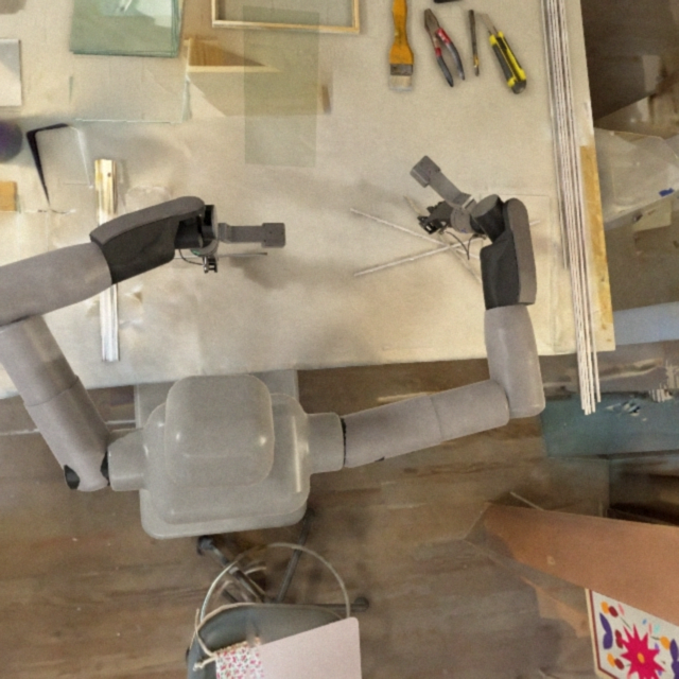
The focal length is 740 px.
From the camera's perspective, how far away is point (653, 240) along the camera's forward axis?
2328mm

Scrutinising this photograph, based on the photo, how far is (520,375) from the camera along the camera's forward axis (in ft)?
4.171

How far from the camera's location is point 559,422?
2.556 m

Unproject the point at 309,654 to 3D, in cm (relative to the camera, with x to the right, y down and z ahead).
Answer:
(-7.0, 72.7, 171.9)

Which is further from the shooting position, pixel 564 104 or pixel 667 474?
pixel 667 474

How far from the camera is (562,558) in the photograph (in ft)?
7.426

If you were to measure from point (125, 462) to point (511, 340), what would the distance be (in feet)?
2.197

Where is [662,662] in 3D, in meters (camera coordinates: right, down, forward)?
(0.987, 0.987, 2.272)

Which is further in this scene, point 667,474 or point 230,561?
point 667,474

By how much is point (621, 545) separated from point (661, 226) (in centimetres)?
97.5

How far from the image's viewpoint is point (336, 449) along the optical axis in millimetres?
1233

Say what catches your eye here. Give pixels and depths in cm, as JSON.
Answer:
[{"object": "shiny metal bar", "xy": [106, 330], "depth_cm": 150.1}, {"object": "brown board", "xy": [639, 553], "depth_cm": 202.9}]

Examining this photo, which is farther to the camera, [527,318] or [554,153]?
[554,153]

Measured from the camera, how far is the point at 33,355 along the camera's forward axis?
1.093 m

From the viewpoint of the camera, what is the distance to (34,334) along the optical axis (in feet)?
3.584

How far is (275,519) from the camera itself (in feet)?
7.157

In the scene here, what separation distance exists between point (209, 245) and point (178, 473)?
464 millimetres

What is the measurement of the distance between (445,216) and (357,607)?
1.432 metres
